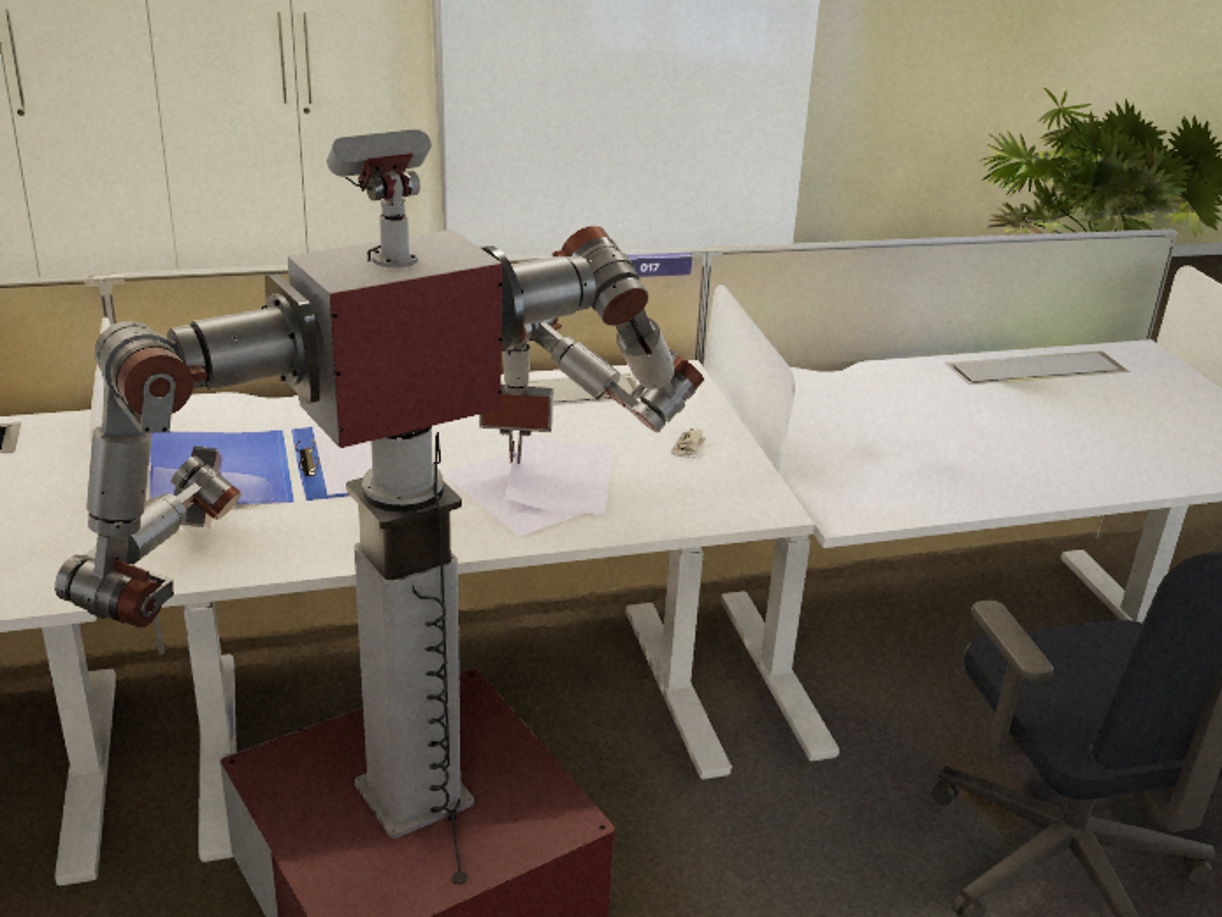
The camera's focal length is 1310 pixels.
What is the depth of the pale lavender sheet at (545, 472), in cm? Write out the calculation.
Actual size ≈ 21.2 cm
Edge pixels: (511, 467), (609, 482)
Size in the image = √((609 - 511)² + (482 - 467)²) = 99 px
Distance from the camera = focal length × actual size / size in the image = 1310 × 21.2 / 99 = 280.5 cm
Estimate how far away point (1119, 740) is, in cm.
237.7
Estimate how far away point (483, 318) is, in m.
2.072
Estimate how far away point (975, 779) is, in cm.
302.9
